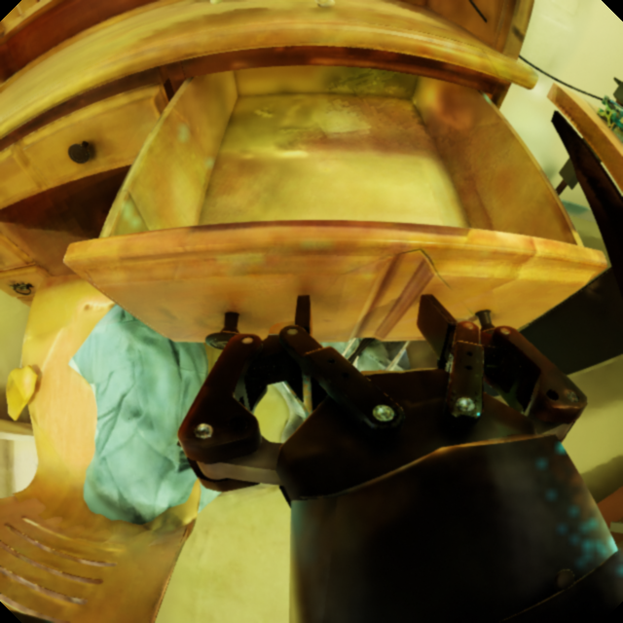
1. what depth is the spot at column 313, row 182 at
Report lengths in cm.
30.9 cm.
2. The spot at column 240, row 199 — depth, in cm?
30.0 cm.
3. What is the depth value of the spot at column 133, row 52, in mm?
161 mm.
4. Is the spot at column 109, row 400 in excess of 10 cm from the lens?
Yes.
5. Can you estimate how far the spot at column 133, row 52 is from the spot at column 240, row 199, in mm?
204 mm.
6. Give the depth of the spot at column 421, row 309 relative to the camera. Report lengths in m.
0.160 m.
